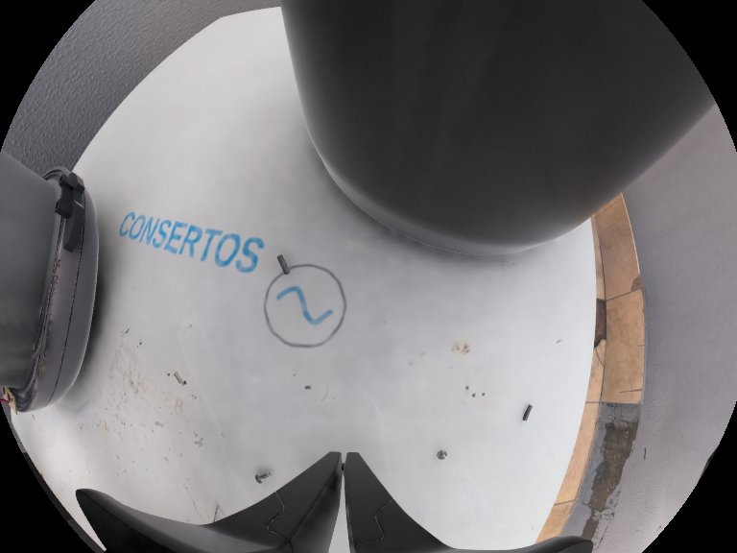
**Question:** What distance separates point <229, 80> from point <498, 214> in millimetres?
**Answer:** about 282 millimetres

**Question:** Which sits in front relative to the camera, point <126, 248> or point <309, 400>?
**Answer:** point <309, 400>

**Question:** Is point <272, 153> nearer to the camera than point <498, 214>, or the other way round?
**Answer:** point <498, 214>

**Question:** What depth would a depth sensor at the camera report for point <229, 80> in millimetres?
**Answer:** about 197 millimetres

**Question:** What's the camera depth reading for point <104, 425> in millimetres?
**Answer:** about 101 millimetres

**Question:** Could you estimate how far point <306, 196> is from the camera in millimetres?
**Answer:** about 150 millimetres

